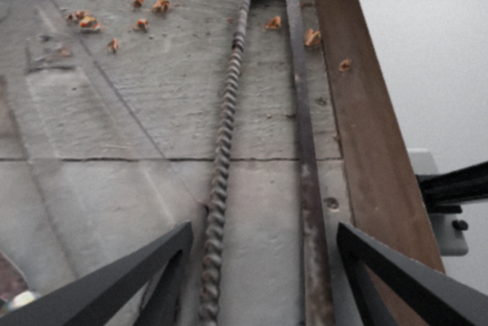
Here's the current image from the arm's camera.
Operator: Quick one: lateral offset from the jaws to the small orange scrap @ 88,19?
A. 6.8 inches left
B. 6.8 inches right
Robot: A
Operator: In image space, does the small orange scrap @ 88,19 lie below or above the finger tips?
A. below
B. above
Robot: B
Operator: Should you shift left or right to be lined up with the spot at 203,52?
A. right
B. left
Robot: B
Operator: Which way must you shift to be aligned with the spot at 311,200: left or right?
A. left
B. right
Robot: B
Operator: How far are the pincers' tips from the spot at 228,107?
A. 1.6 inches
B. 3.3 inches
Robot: B
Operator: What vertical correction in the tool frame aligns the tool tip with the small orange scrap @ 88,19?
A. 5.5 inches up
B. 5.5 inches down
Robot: A
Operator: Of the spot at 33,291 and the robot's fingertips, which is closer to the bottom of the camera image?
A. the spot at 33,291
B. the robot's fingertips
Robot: A
